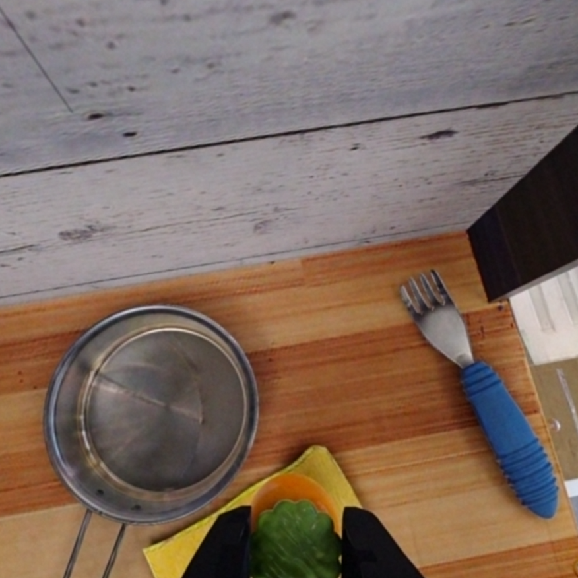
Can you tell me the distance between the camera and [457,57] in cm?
11.7

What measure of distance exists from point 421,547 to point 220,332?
14.8 centimetres

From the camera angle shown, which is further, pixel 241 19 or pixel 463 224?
pixel 463 224

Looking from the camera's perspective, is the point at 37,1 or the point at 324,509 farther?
the point at 324,509

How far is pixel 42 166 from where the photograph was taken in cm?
12.9

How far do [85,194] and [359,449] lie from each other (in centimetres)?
17.7

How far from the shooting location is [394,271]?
0.827 feet

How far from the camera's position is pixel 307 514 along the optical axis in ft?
0.458

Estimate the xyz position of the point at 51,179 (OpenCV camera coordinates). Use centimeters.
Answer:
(-7.6, -3.5, 13.5)

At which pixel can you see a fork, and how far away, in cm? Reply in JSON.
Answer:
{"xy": [538, 479], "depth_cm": 21.0}

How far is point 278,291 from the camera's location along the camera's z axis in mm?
247

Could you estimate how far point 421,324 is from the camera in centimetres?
24.2

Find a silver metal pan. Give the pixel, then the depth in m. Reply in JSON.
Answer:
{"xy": [166, 449], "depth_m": 0.222}

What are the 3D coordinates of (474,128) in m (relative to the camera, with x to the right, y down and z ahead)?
(0.065, -0.056, 0.153)

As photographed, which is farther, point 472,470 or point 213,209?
point 472,470

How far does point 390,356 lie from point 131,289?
15.2 centimetres

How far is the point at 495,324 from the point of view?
0.805 ft

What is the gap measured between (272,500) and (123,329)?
0.392ft

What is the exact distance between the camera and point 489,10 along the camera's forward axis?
0.104 metres
